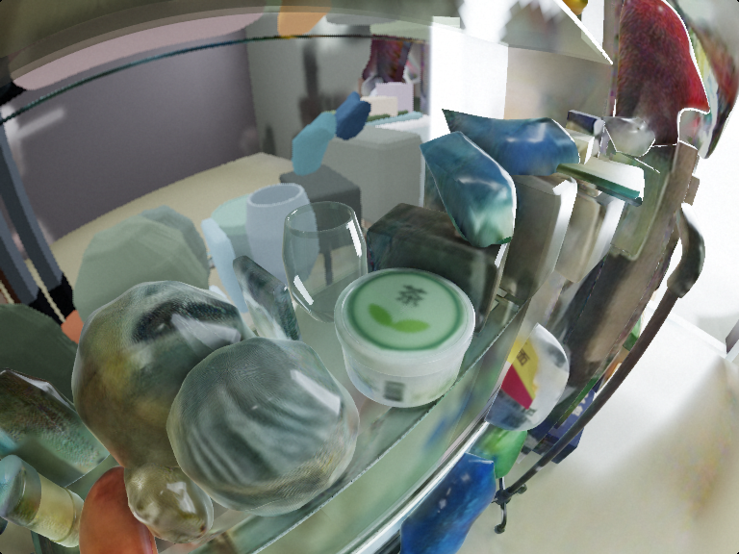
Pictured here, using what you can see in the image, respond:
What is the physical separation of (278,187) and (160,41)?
149 millimetres

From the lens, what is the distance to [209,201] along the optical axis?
20.9cm

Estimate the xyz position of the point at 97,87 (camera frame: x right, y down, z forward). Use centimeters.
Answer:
(-16.2, -11.3, 11.5)

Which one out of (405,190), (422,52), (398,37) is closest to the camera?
(398,37)

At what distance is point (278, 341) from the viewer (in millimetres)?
152

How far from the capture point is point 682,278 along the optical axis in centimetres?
22.5

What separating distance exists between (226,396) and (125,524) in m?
0.142

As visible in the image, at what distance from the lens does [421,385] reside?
19.4 cm

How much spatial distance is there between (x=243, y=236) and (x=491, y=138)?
225 mm

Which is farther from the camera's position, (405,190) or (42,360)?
(405,190)

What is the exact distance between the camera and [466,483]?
0.515 m

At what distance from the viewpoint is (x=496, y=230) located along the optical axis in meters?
0.231

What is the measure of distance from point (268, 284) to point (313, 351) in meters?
0.059

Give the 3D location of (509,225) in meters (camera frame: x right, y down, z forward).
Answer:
(0.108, -0.040, 0.227)

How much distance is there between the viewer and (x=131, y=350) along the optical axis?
11.8cm

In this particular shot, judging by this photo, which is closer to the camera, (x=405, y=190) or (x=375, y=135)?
(x=375, y=135)

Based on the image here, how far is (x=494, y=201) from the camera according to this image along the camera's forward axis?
0.726 feet
